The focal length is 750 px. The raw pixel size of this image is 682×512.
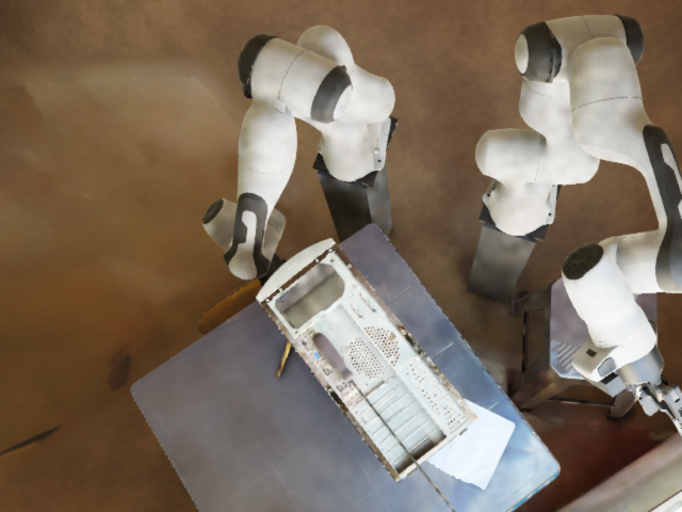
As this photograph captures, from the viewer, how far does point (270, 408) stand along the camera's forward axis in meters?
1.845

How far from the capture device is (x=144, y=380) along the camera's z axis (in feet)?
6.219

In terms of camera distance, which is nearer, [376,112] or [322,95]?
[322,95]

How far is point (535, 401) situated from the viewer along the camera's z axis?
2.351 m

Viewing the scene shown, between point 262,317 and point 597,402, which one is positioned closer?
point 262,317

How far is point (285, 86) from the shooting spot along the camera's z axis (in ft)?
4.351

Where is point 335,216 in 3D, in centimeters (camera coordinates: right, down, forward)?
(-1.8, -12.4, 232.5)

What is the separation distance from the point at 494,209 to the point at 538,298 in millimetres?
485

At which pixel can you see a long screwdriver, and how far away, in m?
[341,366], 1.373 m

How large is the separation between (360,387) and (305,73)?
22.72 inches

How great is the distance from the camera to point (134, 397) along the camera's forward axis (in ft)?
6.186

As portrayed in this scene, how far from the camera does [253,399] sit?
1855 mm

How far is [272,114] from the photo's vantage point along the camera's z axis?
4.387 feet

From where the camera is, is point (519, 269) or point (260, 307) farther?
point (519, 269)

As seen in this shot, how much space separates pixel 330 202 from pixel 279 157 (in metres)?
0.834

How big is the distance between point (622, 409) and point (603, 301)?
1.339 meters

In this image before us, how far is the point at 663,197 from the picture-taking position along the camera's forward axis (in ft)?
3.675

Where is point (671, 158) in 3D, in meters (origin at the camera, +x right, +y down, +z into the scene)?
(0.506, -0.149, 1.145)
